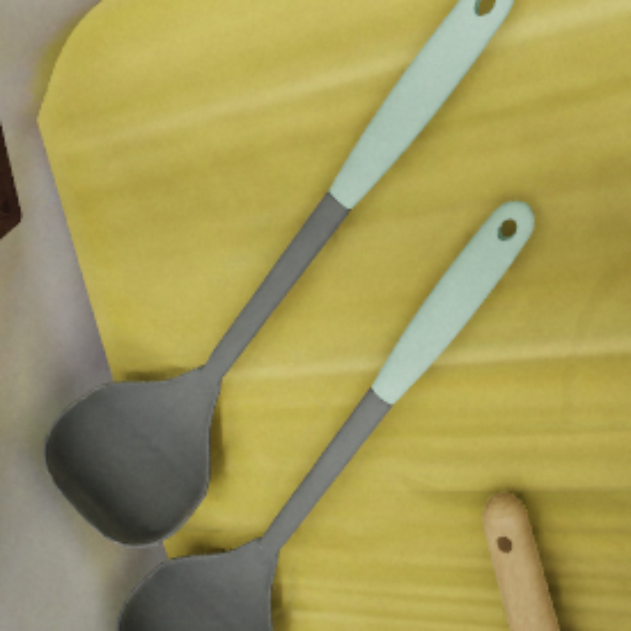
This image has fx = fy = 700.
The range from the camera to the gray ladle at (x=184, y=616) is 424 mm.
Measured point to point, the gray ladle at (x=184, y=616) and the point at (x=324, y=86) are 305 mm apart.
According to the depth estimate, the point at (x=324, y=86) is 289 mm from the camera.
